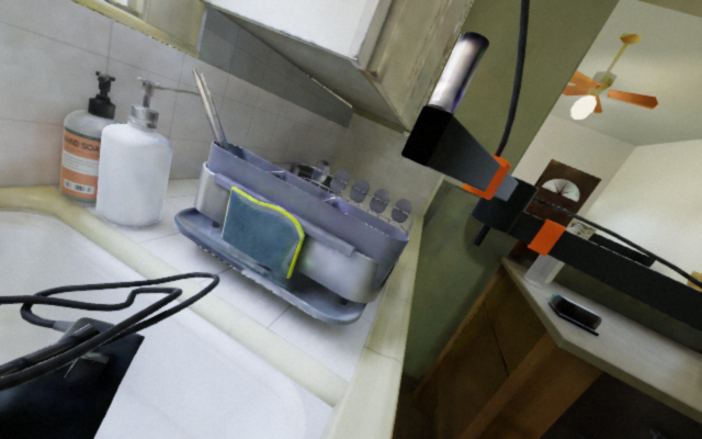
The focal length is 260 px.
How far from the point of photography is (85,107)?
1.254ft

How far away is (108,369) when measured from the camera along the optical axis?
0.480ft

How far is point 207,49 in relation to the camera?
0.506 meters

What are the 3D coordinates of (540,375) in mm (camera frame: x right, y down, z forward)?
(478, 395, 658)

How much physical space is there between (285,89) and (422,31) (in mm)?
399

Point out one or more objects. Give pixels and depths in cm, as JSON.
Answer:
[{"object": "white soap dispenser", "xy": [127, 175], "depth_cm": 34.2}, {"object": "dish rack", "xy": [336, 276], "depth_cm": 32.9}, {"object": "sponge", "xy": [278, 239], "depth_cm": 33.1}]

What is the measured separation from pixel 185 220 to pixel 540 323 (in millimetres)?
913

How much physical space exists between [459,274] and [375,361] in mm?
1133

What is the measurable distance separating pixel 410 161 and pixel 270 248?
1079mm

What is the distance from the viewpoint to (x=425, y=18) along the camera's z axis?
599mm

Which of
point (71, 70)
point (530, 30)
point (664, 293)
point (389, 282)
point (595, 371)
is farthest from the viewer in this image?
point (530, 30)

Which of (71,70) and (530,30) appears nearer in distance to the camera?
(71,70)

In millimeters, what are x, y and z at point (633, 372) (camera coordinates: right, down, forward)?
(643, 348, 592)

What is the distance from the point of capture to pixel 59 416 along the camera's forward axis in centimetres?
12.1

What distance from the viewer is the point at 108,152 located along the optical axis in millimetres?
335

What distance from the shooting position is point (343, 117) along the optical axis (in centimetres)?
125.0

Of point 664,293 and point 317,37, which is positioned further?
point 317,37

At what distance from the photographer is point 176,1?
0.427 metres
